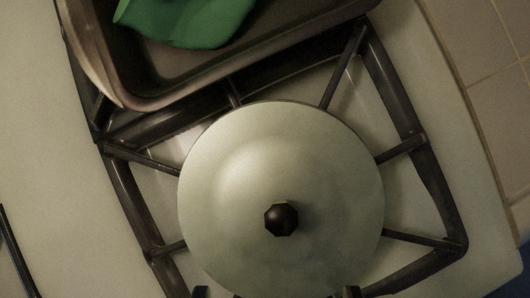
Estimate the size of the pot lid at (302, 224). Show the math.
Actual size ~ 15.4 cm
Edges: (206, 128), (355, 277)
Size in pixels = sqrt((355 - 206)**2 + (277 - 128)**2) = 211 px
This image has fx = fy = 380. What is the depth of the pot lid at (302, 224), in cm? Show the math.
Depth = focal length * actual size / size in pixels = 380 * 15.4 / 211 = 27.7 cm
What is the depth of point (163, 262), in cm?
30.8
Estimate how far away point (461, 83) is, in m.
0.30
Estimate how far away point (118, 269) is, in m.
0.31
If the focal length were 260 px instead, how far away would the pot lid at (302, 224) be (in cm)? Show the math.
Depth = focal length * actual size / size in pixels = 260 * 15.4 / 211 = 19.0 cm
